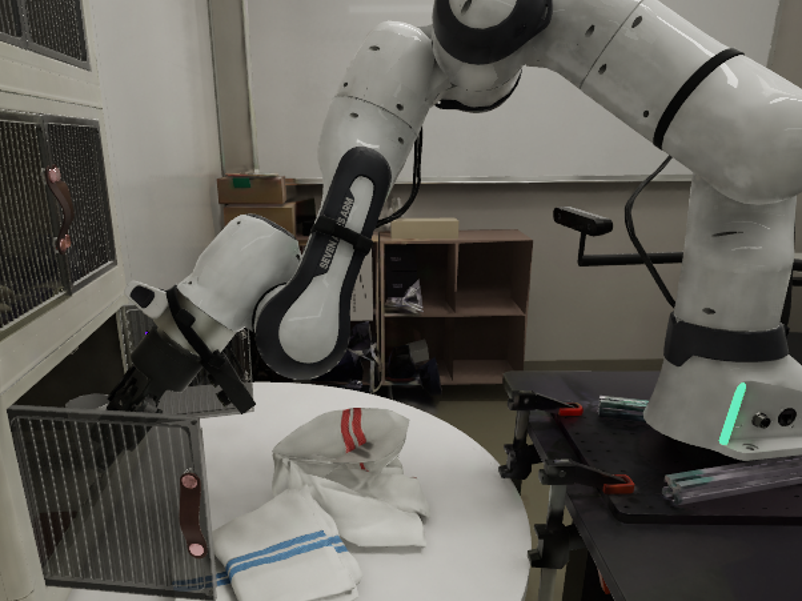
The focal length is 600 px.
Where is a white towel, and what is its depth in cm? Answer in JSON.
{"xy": [365, 511], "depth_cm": 77.8}
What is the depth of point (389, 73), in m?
0.662
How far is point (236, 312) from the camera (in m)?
0.694
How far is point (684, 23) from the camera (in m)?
0.624
